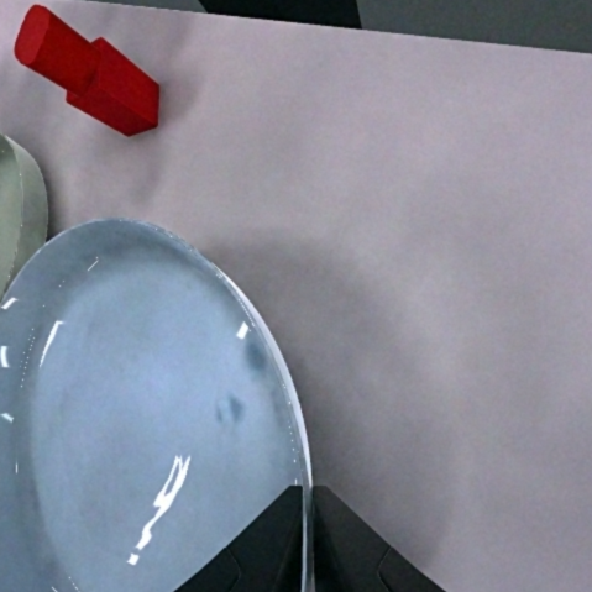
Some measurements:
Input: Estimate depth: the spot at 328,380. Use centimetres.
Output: 12.4
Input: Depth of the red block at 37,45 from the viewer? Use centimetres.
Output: 12.3
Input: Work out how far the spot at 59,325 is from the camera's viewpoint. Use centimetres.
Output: 15.0
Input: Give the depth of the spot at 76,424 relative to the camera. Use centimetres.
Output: 14.1
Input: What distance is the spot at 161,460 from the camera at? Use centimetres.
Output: 11.7
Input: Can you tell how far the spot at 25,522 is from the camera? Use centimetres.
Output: 14.9
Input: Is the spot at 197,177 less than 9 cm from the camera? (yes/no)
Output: No
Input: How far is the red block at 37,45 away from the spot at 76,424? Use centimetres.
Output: 18.5
